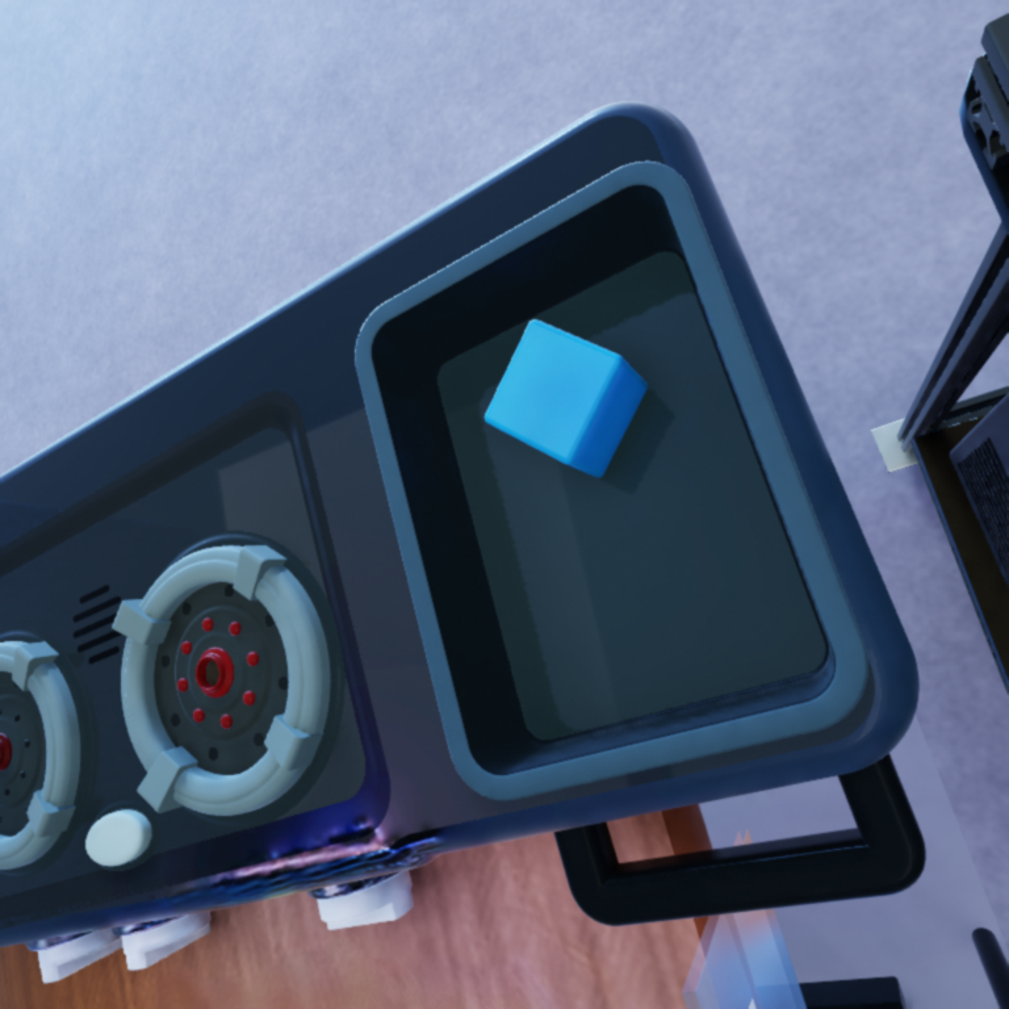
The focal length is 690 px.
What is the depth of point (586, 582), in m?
0.205
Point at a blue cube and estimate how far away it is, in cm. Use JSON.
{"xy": [552, 371], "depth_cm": 18.1}
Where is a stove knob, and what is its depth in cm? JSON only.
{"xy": [70, 957], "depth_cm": 25.7}
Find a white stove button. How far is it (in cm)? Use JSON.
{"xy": [107, 844], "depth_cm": 23.1}
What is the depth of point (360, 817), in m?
0.193
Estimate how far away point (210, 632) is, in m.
0.221
